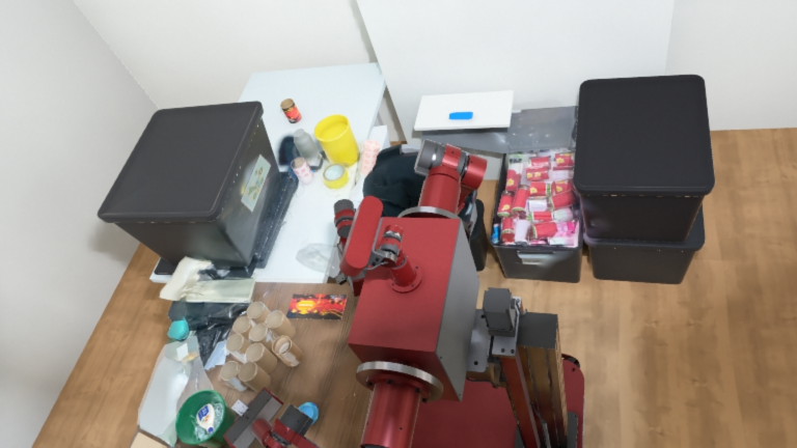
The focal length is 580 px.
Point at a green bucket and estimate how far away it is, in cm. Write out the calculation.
Position in the image: (199, 398)
Edges: (195, 444), (216, 391)
Apparent span = √((216 − 195)² + (444 − 391)²) = 57 px
Real span ≈ 15.5 cm
Depth = focal length × real span / apparent span = 580 × 15.5 / 57 = 157.7 cm
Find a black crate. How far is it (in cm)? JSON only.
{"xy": [221, 171], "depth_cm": 187.3}
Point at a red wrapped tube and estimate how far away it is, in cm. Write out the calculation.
Position in the image: (545, 229)
Edges: (530, 225), (575, 225)
Apparent span = 575 − 530 = 45 px
Real span ≈ 18.2 cm
Depth = focal length × real span / apparent span = 580 × 18.2 / 45 = 234.6 cm
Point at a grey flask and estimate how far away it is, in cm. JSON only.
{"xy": [300, 141], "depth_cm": 224.9}
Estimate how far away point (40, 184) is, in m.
2.79
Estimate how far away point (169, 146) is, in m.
2.03
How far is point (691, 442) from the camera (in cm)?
205.4
